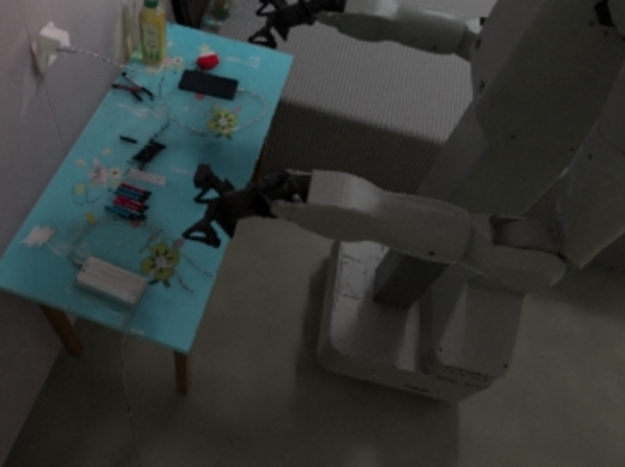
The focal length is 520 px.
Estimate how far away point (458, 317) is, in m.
1.48
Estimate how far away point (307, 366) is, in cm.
177.9
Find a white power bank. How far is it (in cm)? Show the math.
Pixel: (98, 277)
Opposite edges: (81, 268), (143, 295)
Span in pixels = √((143 - 81)² + (295 - 268)²) = 68 px
True span ≈ 15.4 cm
Distance from the camera = focal length × true span / span in pixels = 520 × 15.4 / 68 = 117.8 cm
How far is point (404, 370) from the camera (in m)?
1.56
